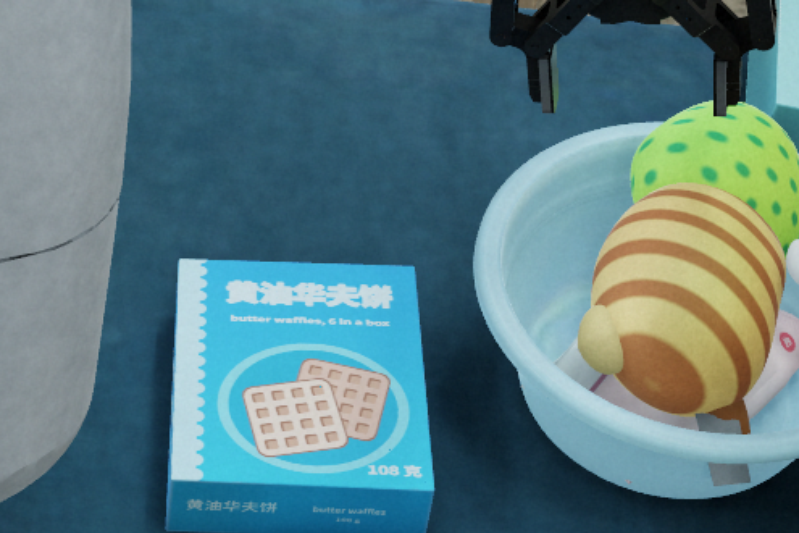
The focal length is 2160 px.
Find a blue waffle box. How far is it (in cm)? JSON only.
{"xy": [292, 430], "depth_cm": 115.4}
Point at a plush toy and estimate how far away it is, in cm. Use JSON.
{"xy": [673, 285], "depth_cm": 112.7}
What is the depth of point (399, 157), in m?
1.371
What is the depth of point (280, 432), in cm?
115.2
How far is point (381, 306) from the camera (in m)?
1.222
